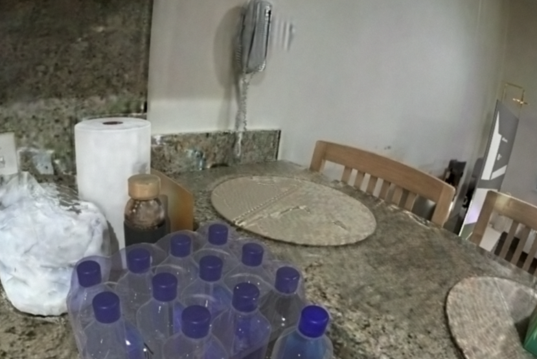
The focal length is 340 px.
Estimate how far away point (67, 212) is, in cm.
49.9
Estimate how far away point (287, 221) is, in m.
0.645
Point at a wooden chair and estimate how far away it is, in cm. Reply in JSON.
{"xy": [534, 219], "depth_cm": 71.3}
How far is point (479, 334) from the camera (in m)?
0.372
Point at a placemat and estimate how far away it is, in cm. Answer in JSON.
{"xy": [331, 225], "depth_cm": 64.9}
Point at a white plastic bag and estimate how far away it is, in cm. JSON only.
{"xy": [44, 245], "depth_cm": 44.2}
